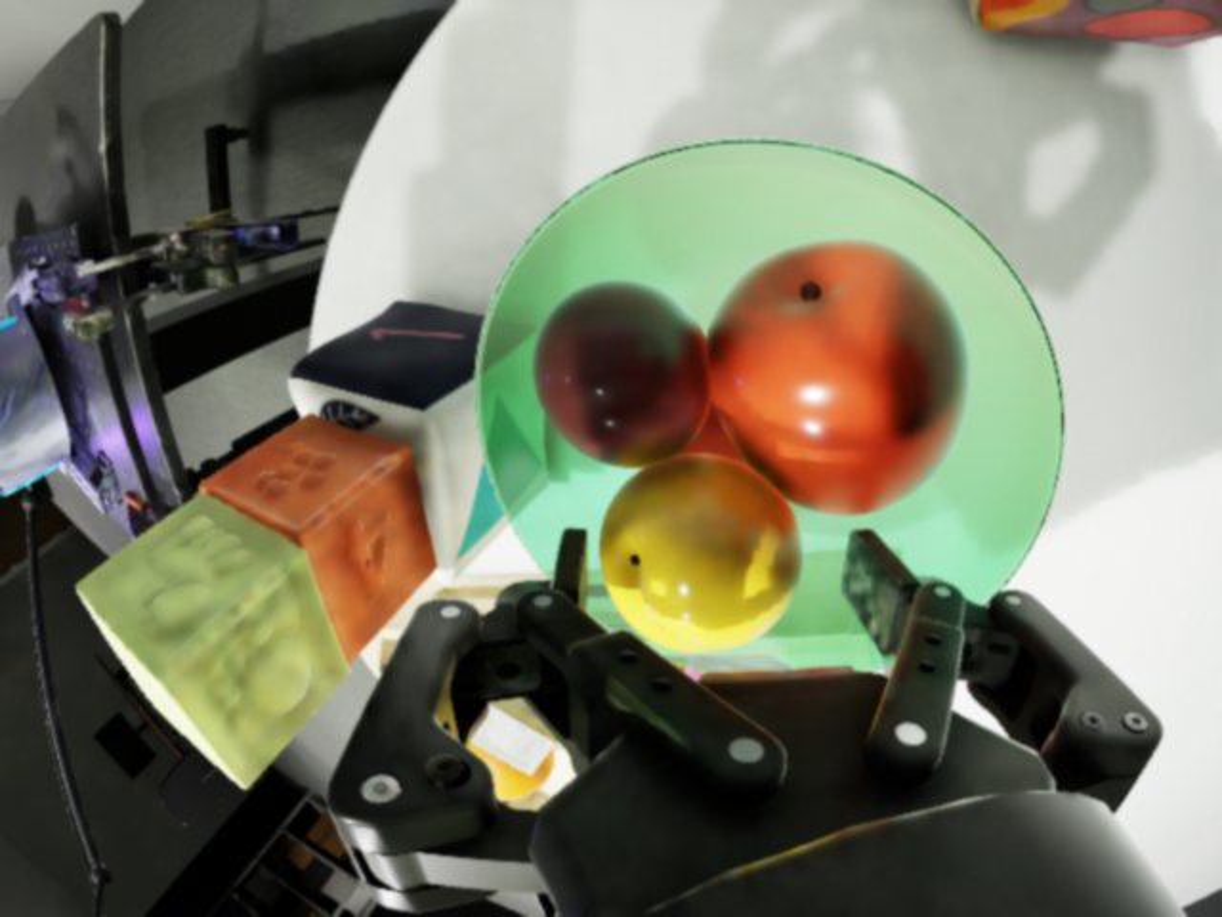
Query: The yellow apple @ [711, 522] — how wide is it in reality? [cm] Just the number.
Result: 5.7
Query: Does the dark red plum @ [644, 354] fit in 2 cm of space side to side?
Result: No.
